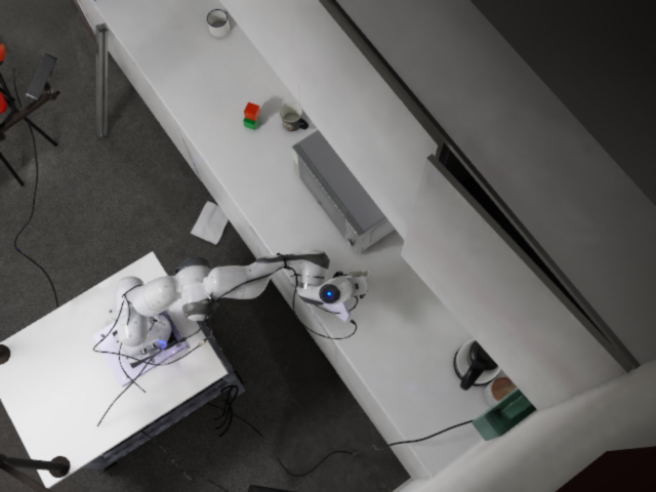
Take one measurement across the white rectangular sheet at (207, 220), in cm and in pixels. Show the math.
Physical size ≈ 14.9 cm
Opposite edges: (198, 216), (223, 228)
Size in pixels = √((223 - 198)² + (228 - 216)²) = 28 px
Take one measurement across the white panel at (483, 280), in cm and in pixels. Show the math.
Physical size ≈ 60.3 cm
Opposite edges: (414, 206), (586, 390)
Size in pixels = √((586 - 414)² + (390 - 206)²) = 252 px
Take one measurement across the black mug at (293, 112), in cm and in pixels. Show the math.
Physical size ≈ 11.6 cm
Opposite edges: (292, 102), (295, 131)
Size in pixels = √((295 - 292)² + (131 - 102)²) = 29 px
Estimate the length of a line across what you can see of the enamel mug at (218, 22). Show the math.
Physical size ≈ 11.4 cm
Opposite edges: (218, 9), (218, 36)
Size in pixels = 36 - 9 = 27 px
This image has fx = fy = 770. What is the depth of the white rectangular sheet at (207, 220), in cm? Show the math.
Depth = focal length · physical size / size in pixels = 770 · 14.9 / 28 = 409.8 cm
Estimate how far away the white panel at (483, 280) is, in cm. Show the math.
Depth = focal length · physical size / size in pixels = 770 · 60.3 / 252 = 184.2 cm
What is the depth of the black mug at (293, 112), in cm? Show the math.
Depth = focal length · physical size / size in pixels = 770 · 11.6 / 29 = 308.0 cm
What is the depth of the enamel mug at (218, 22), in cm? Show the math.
Depth = focal length · physical size / size in pixels = 770 · 11.4 / 27 = 325.1 cm
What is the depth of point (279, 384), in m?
3.773
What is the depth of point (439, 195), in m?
1.764
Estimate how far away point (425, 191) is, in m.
1.819
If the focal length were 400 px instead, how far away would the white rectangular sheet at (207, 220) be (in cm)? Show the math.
Depth = focal length · physical size / size in pixels = 400 · 14.9 / 28 = 212.9 cm
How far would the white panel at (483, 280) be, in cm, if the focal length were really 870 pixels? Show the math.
Depth = focal length · physical size / size in pixels = 870 · 60.3 / 252 = 208.2 cm
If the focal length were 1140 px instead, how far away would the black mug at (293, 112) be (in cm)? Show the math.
Depth = focal length · physical size / size in pixels = 1140 · 11.6 / 29 = 456.0 cm
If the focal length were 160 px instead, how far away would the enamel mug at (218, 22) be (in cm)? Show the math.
Depth = focal length · physical size / size in pixels = 160 · 11.4 / 27 = 67.6 cm
